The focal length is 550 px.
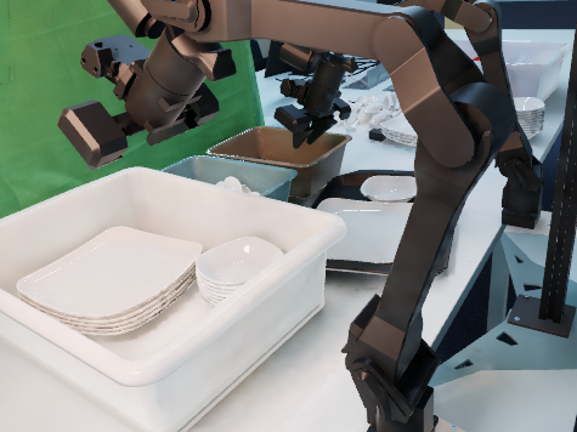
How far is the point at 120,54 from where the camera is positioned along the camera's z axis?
58.8cm

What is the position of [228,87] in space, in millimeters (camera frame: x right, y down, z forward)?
(-148, -323, 1395)

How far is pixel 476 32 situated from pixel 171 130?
1.801 ft

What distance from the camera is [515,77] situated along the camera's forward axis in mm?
1628

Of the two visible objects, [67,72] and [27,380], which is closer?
[27,380]

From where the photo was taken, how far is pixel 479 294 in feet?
6.860

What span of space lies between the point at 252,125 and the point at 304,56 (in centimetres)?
46.5

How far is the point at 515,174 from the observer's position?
38.16 inches

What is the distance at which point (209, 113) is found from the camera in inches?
26.15

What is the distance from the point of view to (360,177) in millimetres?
1263

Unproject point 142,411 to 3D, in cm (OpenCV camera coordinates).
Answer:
(-16.4, 22.1, 62.9)

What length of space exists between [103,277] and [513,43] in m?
1.656

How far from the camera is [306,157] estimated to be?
1.401 m

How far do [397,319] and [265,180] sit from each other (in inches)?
28.30

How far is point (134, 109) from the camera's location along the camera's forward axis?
586mm

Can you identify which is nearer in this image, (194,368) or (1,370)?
(194,368)

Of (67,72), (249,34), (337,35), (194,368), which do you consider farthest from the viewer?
(67,72)
